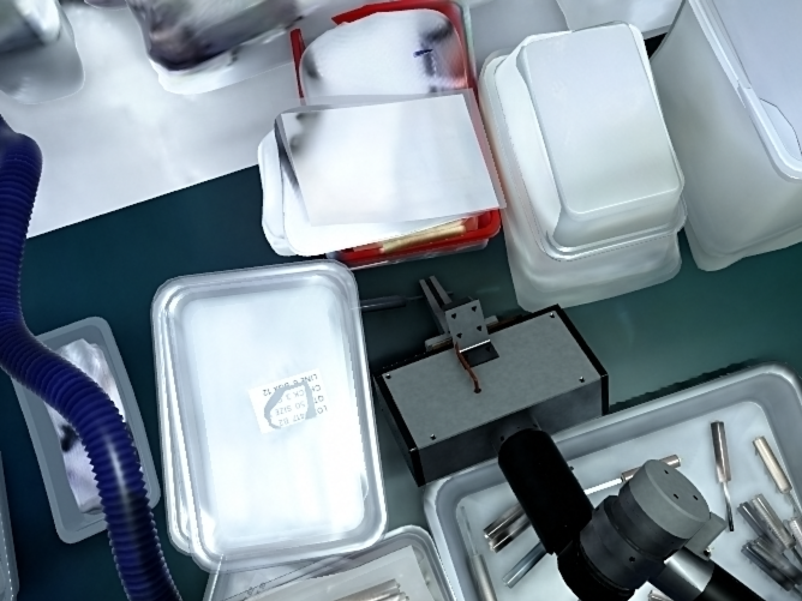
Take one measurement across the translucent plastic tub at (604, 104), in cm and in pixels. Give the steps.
Real size ~ 16.3 cm
Opposite edges: (562, 34), (620, 248)
Apparent size = sqrt((620 - 562)**2 + (248 - 34)**2) = 222 px
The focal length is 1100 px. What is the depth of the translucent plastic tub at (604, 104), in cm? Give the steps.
Distance = focal length * real size / apparent size = 1100 * 16.3 / 222 = 80.8 cm
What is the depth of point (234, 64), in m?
0.892
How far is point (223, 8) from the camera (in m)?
0.840
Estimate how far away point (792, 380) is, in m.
0.865
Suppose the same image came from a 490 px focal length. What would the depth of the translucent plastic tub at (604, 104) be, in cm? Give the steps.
Distance = focal length * real size / apparent size = 490 * 16.3 / 222 = 36.0 cm
